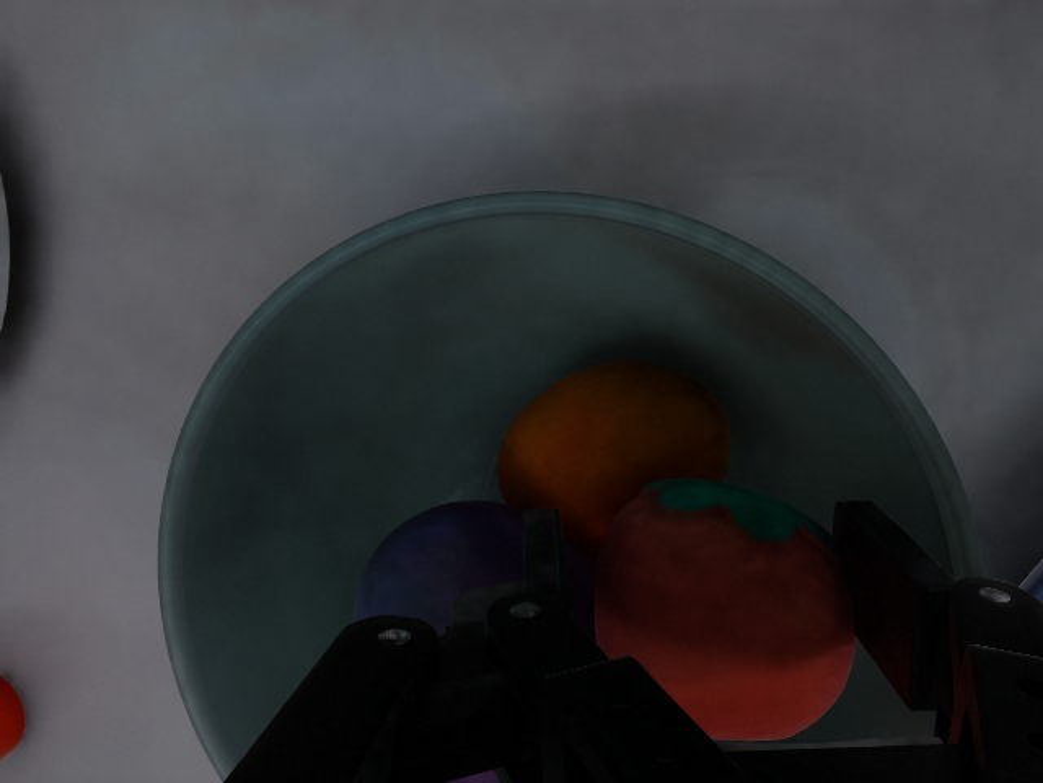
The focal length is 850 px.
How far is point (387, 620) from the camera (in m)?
0.122
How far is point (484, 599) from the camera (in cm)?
13.7
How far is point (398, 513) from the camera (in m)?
0.244
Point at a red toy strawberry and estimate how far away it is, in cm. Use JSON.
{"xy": [688, 579], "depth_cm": 14.8}
